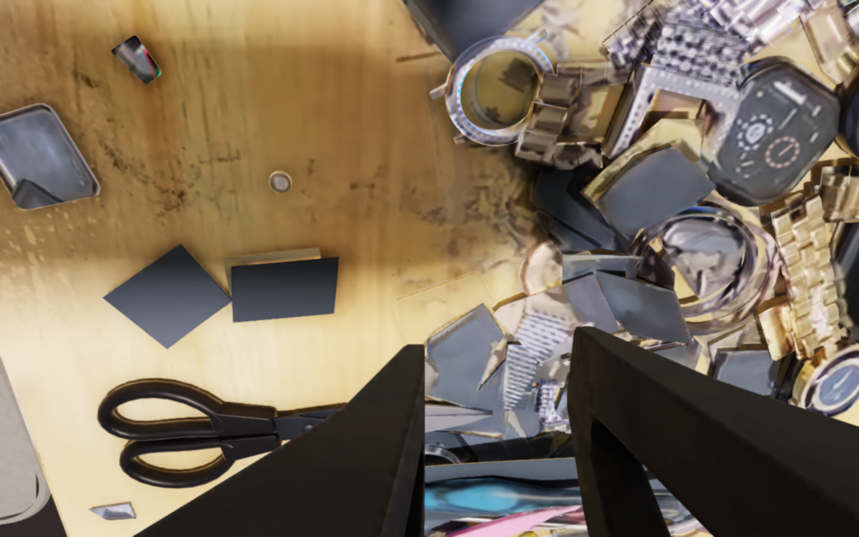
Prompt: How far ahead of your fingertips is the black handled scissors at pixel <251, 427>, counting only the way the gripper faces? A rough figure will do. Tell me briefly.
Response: Roughly 16 centimetres ahead of the tips.

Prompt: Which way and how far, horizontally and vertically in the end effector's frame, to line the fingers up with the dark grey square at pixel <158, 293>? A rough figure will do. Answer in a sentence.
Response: Aligning the claw with the dark grey square at pixel <158, 293> in the gripper's own frame takes 12 centimetres to the left and 7 centimetres down.

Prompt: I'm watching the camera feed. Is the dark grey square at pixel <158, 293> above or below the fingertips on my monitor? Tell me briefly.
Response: The dark grey square at pixel <158, 293> appears above the fingertips in the frame.

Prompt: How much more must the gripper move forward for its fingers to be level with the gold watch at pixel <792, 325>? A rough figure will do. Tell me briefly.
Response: Close to 16 centimetres.

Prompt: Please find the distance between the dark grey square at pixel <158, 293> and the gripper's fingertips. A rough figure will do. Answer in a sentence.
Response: Distance is 21 centimetres.

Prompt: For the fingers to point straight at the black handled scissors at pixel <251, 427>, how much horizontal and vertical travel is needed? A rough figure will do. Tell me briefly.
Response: 9 centimetres to the left and 15 centimetres down.

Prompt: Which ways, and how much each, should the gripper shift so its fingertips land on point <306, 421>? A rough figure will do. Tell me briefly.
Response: 7 centimetres to the left, 14 centimetres down and 16 centimetres forward.

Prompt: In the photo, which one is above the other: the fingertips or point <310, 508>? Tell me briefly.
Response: In the photo, the fingertips are above point <310, 508>.

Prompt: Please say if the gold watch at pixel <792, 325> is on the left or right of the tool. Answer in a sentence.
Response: I'm going with right.

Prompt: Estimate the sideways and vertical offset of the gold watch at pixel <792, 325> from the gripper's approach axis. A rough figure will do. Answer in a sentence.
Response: Move the gripper 14 centimetres to the right and 9 centimetres down.

